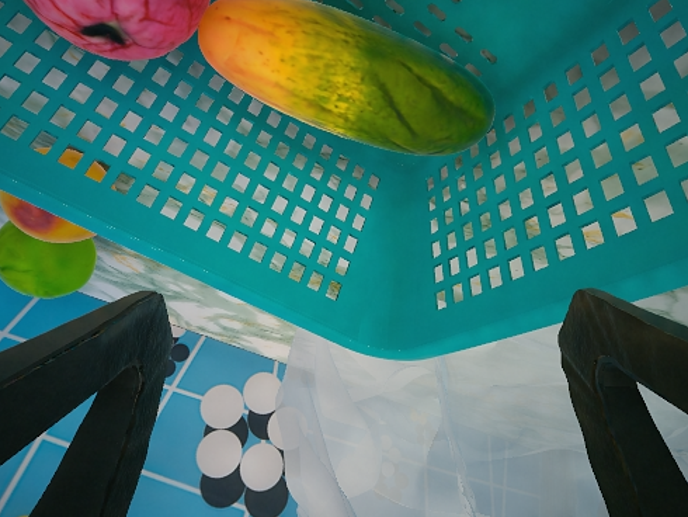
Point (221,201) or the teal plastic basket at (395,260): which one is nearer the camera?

Point (221,201).

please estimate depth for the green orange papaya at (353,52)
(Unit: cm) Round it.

16 cm.

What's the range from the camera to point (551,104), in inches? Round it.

7 in.

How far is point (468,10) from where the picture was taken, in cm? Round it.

18 cm.

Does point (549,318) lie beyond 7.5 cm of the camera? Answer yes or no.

Yes.

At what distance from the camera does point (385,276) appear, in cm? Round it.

23 cm.

